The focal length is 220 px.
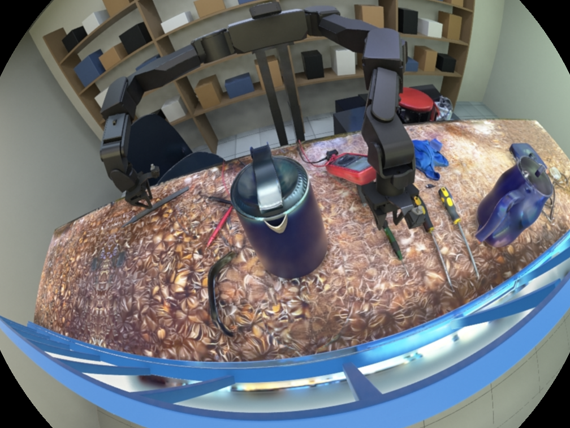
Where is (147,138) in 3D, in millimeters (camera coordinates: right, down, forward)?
(-1011, -549, 1316)

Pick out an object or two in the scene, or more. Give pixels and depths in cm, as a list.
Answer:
- grey metal flat file [139,217]: 65.2 cm
- blue cloth rag [431,154]: 51.5 cm
- dark blue kettle [261,201]: 28.6 cm

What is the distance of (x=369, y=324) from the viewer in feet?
1.219

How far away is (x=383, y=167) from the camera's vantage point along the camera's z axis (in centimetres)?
32.6

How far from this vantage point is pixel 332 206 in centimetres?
53.4

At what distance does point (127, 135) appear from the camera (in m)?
0.490

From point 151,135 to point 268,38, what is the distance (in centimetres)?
119.8

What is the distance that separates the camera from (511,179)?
0.272 meters

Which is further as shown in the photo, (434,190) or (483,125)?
(483,125)

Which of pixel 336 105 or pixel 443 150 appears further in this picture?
pixel 336 105

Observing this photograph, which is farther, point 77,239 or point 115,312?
point 77,239

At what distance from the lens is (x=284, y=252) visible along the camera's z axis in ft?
1.177

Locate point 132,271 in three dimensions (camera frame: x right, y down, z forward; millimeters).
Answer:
(-470, 177, 543)

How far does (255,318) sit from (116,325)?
17.89 inches

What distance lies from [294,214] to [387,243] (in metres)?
0.275

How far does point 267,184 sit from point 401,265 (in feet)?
1.115

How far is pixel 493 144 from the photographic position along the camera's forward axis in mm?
535

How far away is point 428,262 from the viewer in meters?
0.406
